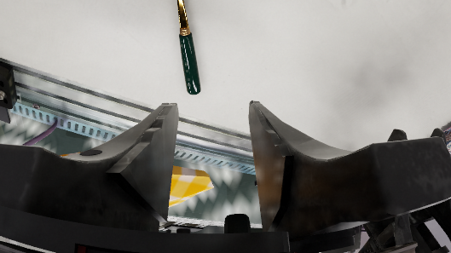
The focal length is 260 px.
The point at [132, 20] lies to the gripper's left.
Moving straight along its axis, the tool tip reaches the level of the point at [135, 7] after 8.3 centimetres.
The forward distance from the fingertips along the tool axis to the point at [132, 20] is 8.2 centimetres.
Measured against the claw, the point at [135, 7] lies left.
